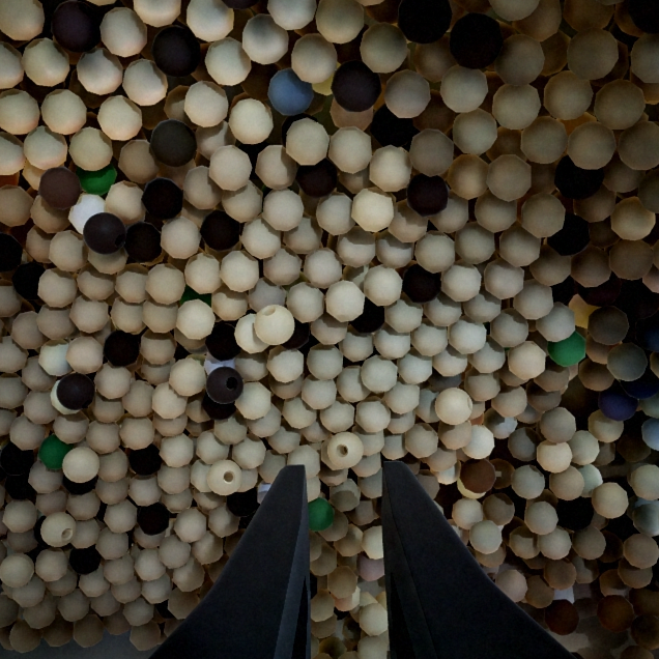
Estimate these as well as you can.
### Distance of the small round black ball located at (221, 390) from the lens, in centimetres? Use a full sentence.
The camera is separated from the small round black ball located at (221, 390) by 11.2 cm.

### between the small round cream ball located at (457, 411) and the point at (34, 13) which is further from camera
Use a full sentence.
Between the small round cream ball located at (457, 411) and the point at (34, 13), the more distant from the lens is the small round cream ball located at (457, 411).

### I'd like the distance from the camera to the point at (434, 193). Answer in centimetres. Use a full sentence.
In camera coordinates, the point at (434, 193) has a depth of 9.5 cm.

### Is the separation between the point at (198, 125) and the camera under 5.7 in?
yes

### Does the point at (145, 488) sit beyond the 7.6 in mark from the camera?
no

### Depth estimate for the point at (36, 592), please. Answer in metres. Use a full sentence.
Along the camera's viewing axis, the point at (36, 592) is 0.134 m out.

